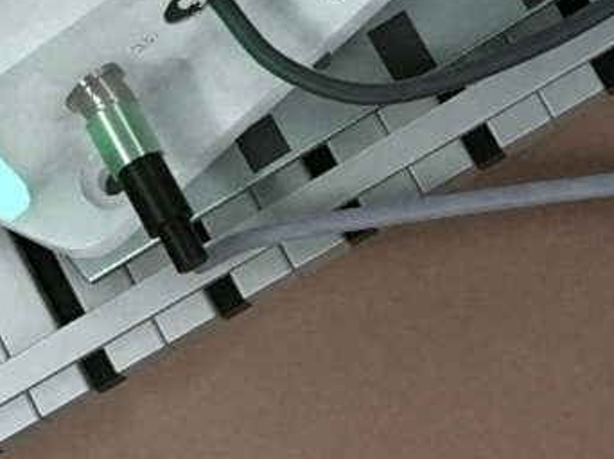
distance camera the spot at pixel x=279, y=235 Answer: 83.4 centimetres
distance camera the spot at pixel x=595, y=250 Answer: 84.8 centimetres
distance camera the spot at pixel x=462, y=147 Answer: 84.7 centimetres
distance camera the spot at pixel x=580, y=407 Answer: 84.2 centimetres
